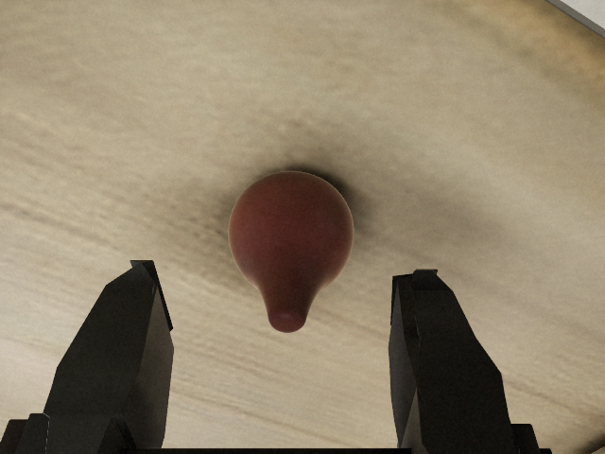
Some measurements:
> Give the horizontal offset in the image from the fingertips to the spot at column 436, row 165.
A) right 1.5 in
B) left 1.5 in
A)
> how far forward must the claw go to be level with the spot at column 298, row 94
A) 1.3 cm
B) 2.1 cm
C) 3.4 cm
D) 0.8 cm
C)
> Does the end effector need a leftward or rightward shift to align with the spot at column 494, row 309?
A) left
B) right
B)
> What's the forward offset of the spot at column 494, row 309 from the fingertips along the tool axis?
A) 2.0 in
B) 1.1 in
B)
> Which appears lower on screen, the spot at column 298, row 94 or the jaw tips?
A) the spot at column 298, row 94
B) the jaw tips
B)
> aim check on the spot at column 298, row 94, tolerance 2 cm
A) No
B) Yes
A)
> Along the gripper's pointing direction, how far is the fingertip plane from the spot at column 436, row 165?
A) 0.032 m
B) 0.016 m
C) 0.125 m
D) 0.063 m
A)
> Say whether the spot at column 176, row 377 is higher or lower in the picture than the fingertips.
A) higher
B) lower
B)
